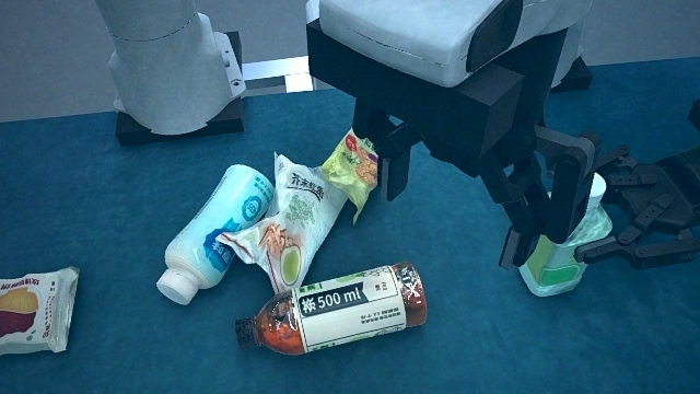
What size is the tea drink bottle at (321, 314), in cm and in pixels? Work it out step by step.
Real size ≈ 17.2 cm
Opposite edges: (253, 331), (423, 290)
Size in pixels = √((423 - 253)² + (331 - 290)²) = 175 px
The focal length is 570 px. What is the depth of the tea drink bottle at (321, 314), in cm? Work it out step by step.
Depth = focal length × real size / size in pixels = 570 × 17.2 / 175 = 56.0 cm
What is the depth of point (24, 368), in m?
0.599
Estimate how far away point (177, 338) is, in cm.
61.3
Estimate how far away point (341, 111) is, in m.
0.825
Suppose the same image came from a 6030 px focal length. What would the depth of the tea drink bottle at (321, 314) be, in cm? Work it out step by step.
Depth = focal length × real size / size in pixels = 6030 × 17.2 / 175 = 592.7 cm
